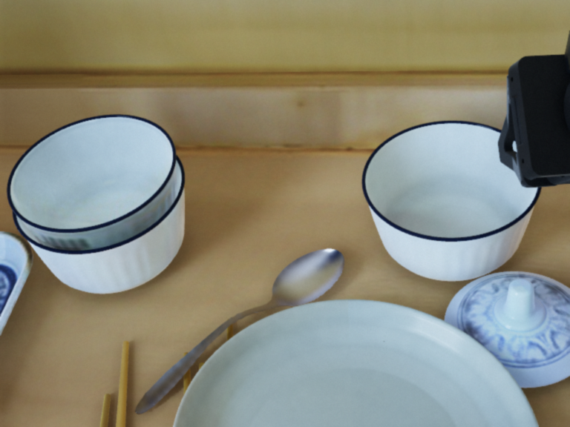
distance from camera to the white bowl @ (430, 230)?
about 62.5 cm

distance from camera to the spot at (159, 262)?
about 61.3 cm

distance from camera to the spot at (311, 269)?
about 61.4 cm

